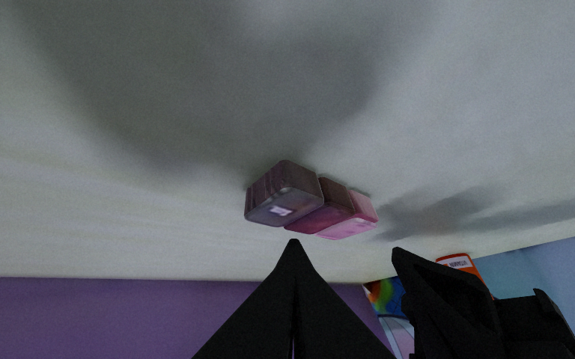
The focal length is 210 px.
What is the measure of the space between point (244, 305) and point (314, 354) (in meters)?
0.02

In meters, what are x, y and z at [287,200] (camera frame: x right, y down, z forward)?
(0.000, 0.010, 0.103)

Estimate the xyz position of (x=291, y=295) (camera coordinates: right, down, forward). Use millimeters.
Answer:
(1, 34, 61)

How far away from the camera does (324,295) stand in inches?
2.41

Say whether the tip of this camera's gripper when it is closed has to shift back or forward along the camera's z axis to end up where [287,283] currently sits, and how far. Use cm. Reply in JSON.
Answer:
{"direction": "back", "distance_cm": 4.6}

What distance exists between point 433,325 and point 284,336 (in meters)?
0.15

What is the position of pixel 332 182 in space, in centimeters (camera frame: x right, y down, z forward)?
(2.7, 0.2, 12.7)

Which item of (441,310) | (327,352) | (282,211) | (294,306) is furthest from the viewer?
(441,310)

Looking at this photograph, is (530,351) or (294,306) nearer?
(294,306)

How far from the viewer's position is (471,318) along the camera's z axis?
0.15 meters

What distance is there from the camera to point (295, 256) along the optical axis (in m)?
0.09

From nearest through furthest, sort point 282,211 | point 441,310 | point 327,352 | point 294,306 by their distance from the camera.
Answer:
point 327,352
point 294,306
point 282,211
point 441,310

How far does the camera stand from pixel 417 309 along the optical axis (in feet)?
0.48

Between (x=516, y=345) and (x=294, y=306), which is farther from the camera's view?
(x=516, y=345)

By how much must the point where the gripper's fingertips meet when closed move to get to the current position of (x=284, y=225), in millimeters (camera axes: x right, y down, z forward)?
(-6, -8, 16)

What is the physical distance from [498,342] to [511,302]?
2.18 inches

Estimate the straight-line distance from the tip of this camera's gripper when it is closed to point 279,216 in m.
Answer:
0.02

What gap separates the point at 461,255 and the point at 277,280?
429 mm

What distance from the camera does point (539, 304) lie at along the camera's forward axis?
15.2cm

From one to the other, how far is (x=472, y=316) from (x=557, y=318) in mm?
50

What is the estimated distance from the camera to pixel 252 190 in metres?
0.12

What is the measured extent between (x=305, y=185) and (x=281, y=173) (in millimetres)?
14

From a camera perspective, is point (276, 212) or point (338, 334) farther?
point (276, 212)

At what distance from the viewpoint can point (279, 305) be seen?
2.23 inches

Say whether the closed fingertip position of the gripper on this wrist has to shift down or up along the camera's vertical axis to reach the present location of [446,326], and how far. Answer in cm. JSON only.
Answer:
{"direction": "down", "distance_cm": 5.8}

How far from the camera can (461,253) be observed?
14.27 inches

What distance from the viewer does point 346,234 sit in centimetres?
15.2
